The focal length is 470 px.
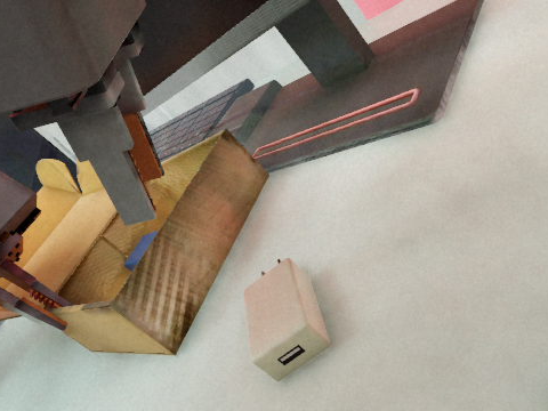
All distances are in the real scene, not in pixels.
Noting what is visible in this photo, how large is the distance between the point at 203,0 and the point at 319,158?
15.1 centimetres

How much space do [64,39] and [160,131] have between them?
24.51 inches

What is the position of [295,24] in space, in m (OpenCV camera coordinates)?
(0.018, -0.153, 0.399)

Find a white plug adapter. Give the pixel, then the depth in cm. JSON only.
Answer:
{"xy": [274, 328], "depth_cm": 22.5}

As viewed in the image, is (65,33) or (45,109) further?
(45,109)

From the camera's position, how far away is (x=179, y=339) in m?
0.312

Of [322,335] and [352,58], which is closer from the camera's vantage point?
[322,335]

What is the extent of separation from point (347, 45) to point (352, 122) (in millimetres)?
84

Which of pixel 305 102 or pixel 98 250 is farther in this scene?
pixel 305 102

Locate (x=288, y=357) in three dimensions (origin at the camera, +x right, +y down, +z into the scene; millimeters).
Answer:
(7, 72, 222)

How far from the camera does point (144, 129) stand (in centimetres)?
24.5

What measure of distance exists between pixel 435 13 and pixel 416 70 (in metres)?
0.081

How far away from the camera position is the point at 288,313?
22.6 cm

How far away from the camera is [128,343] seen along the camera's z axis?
1.083 feet

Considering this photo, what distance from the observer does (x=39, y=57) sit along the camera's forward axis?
0.136 meters

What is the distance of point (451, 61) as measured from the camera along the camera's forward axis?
1.045ft

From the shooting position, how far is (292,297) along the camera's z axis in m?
0.232

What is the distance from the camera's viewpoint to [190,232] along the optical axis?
0.336 m
